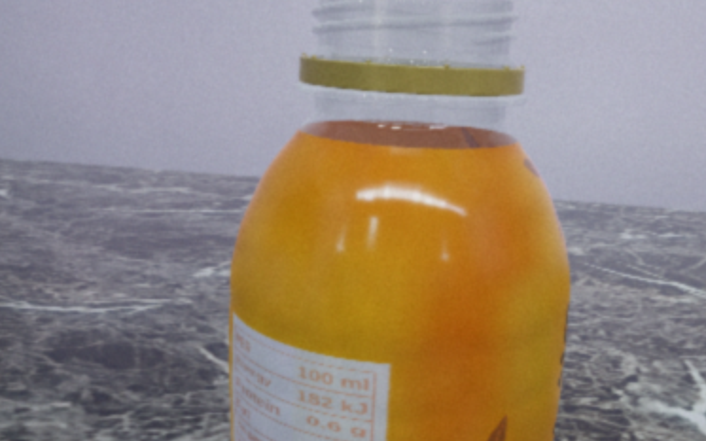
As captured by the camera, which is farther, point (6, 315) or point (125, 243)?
point (125, 243)

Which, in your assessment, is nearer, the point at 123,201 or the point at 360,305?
the point at 360,305

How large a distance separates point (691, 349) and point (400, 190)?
0.706ft

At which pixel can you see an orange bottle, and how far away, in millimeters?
[347, 426], 124 millimeters

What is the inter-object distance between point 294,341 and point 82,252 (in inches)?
11.36

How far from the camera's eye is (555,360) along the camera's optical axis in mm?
135

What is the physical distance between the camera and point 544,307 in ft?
0.421

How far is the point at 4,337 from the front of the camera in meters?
0.282

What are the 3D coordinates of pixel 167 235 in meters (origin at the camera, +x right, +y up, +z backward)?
(-0.098, -0.008, -0.424)

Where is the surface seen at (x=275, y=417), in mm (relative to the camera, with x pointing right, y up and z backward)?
(-13, -32, -131)

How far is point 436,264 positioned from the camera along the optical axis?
0.391ft

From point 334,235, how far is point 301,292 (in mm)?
10

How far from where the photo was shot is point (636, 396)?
25.1cm

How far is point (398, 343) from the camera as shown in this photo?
12.0 centimetres

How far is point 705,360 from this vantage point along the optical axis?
28.2 cm

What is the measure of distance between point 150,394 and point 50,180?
35.2 cm

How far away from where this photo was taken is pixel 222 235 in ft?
1.405

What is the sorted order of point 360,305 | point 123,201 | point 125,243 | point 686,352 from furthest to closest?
point 123,201 → point 125,243 → point 686,352 → point 360,305
